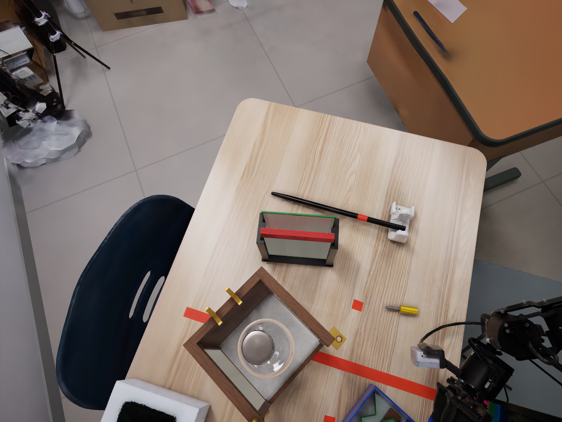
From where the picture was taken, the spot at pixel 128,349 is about 80.7 centimeters away.
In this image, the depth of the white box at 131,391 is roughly 63.8 centimeters.
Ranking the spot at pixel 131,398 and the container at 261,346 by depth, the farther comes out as the spot at pixel 131,398.
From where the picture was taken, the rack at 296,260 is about 77.8 centimeters away.
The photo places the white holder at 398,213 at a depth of 77.9 centimeters.
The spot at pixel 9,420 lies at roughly 112.0 centimeters from the camera.
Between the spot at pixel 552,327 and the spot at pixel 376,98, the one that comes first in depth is the spot at pixel 552,327.
